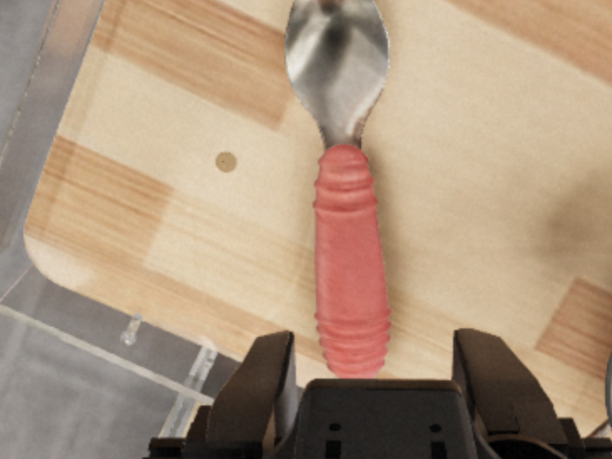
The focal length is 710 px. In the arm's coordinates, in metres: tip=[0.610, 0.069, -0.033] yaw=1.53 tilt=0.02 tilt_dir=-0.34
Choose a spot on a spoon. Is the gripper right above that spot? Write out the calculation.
Spoon: at (330, 87)
Where the gripper would land: (378, 302)
Error right in the picture ≈ -0.015 m
Error up in the picture ≈ 0.067 m
Picture right, in the arm's axes = (cos(yaw), sin(yaw)) = (cos(1.53), sin(1.53)) = (0.041, 0.999)
Picture up, in the arm's axes = (-sin(yaw), cos(yaw)) = (-0.999, 0.041)
Move = error right · picture right + error up · picture up = -0.015 · (0.041, 0.999) + 0.067 · (-0.999, 0.041) = (-0.068, -0.012) m
New position = tip + move = (0.610, 0.069) + (-0.068, -0.012) = (0.542, 0.057) m
Length of the move = √((-0.068)² + (-0.012)²) = 0.069 m
Lined up (within 0.02 m)? 0.069 ≥ 0.02, so no
